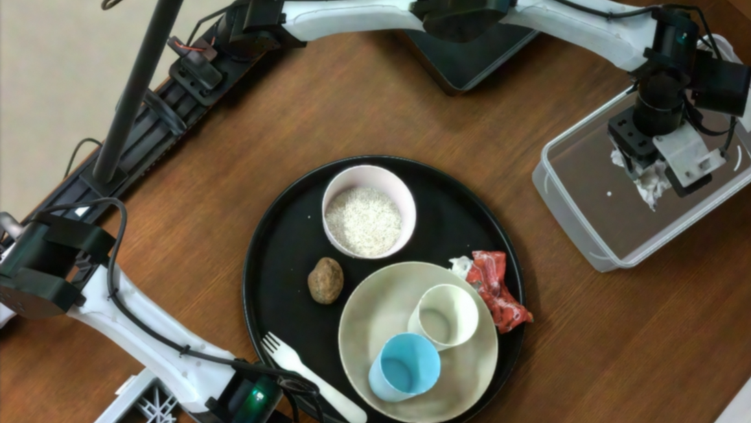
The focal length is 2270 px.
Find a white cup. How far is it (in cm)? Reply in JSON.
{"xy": [446, 316], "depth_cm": 281.9}
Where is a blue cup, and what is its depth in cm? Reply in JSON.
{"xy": [403, 357], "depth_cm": 277.9}
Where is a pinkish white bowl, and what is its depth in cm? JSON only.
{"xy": [372, 178], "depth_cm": 283.2}
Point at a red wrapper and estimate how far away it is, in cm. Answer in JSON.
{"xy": [485, 275], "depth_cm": 284.5}
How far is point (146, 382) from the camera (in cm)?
266.0
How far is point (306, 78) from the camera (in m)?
2.878
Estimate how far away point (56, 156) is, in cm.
352.9
